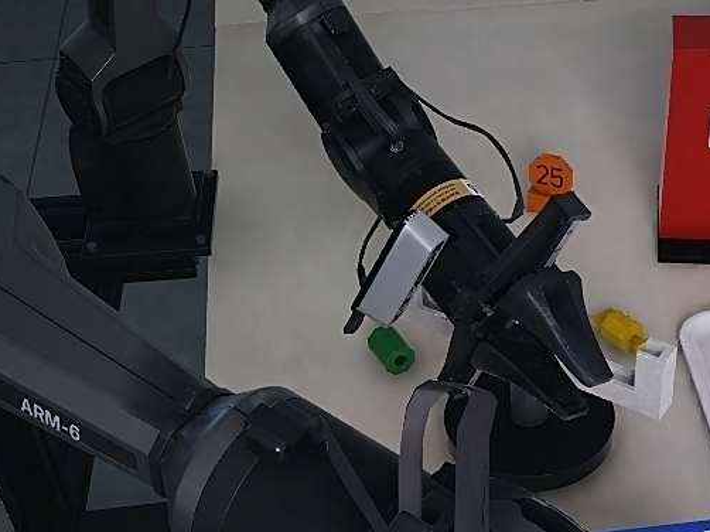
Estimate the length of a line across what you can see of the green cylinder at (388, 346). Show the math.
Real size ≈ 4.3 cm
Edges: (374, 329), (408, 370)
Apparent size = √((408 - 374)² + (370 - 329)²) = 53 px
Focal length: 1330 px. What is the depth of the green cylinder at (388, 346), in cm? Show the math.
Depth = focal length × real size / apparent size = 1330 × 4.3 / 53 = 107.9 cm
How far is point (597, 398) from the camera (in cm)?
102.2
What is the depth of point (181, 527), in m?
0.375
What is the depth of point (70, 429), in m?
0.400
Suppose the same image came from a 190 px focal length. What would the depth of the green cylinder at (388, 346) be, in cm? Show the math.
Depth = focal length × real size / apparent size = 190 × 4.3 / 53 = 15.4 cm
